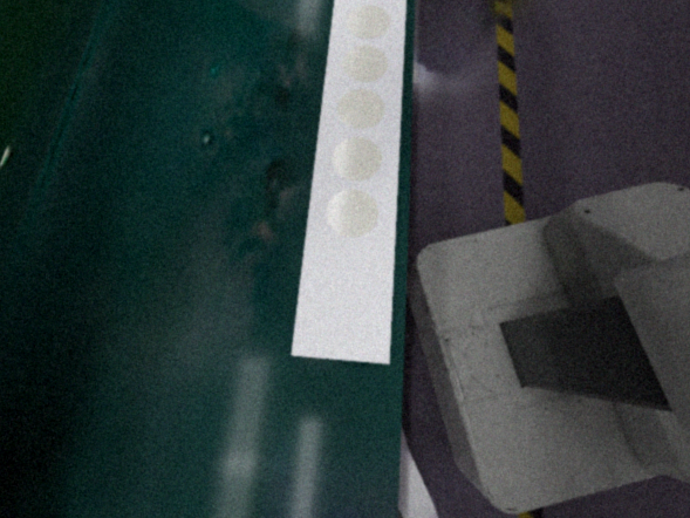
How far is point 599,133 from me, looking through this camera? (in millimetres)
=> 1097
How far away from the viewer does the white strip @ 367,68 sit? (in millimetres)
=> 293
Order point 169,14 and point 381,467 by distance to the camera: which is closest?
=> point 381,467
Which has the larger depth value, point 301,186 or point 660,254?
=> point 660,254
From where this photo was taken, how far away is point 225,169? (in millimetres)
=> 276
